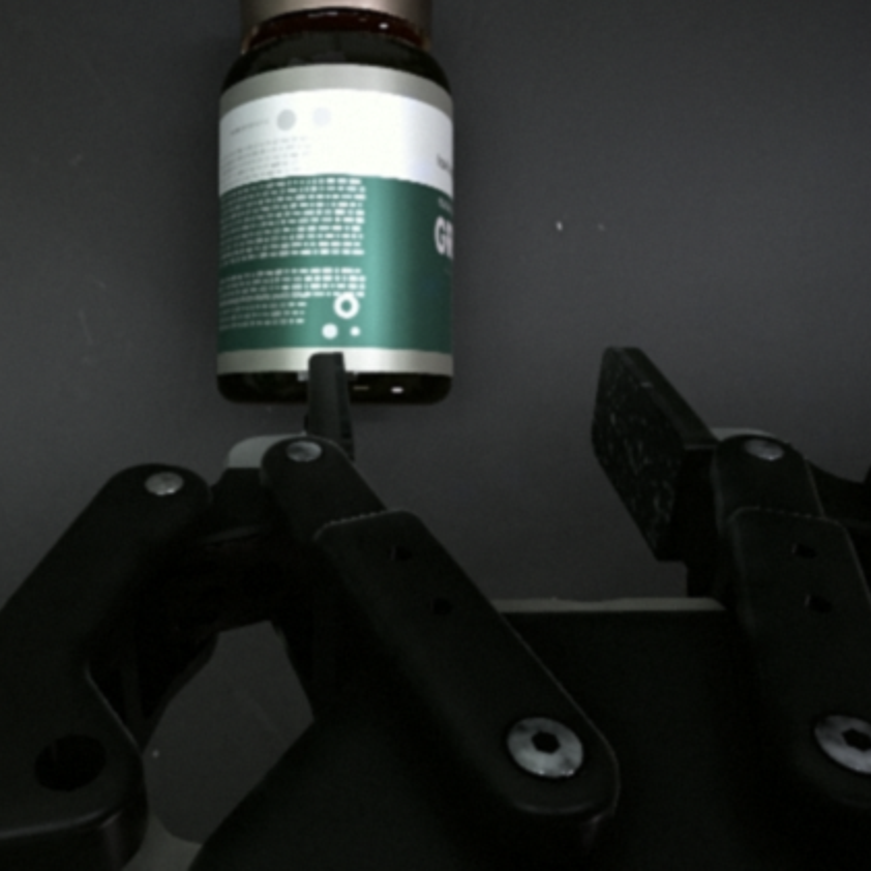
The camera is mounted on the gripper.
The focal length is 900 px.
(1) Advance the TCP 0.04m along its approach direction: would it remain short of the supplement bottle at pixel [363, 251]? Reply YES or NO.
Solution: YES
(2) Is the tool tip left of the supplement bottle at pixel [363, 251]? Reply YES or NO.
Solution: NO
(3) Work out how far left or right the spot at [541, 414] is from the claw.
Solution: For the spot at [541, 414]: 0.043m right.
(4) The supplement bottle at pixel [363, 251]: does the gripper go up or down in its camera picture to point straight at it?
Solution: Needs to go up.
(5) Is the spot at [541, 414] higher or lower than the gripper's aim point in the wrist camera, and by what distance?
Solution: About 0.054m down.
